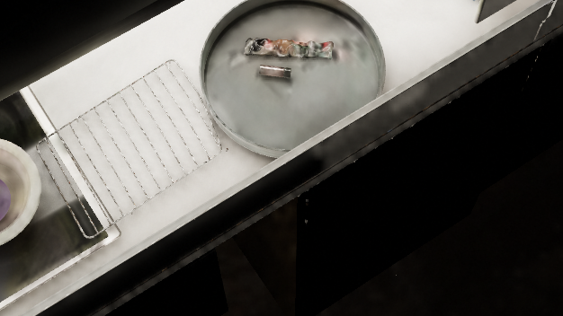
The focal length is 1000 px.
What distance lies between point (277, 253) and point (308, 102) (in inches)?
17.33

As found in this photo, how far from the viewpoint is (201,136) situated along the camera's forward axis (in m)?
1.38

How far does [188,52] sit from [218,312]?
0.71 meters

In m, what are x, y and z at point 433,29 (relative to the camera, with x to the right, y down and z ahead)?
(0.220, -0.186, 1.447)

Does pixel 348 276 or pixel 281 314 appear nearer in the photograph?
pixel 348 276

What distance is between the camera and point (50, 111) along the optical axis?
1.40 metres

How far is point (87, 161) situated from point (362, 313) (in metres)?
0.98

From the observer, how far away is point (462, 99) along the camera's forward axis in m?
1.46

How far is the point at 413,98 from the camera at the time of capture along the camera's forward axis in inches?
52.49

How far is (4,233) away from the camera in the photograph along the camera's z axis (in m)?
1.28

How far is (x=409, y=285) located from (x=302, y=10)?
93.0 cm

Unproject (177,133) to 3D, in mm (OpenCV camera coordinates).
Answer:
(-143, -34, 1383)

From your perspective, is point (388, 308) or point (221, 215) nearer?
point (221, 215)

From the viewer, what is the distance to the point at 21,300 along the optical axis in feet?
4.22

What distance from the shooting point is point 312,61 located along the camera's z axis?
1420 mm

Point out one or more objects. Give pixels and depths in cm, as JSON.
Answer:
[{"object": "wrapper", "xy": [259, 47], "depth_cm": 142.4}, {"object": "battery", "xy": [270, 71], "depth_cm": 139.9}]

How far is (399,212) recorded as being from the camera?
1780mm

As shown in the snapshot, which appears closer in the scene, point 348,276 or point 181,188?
point 181,188
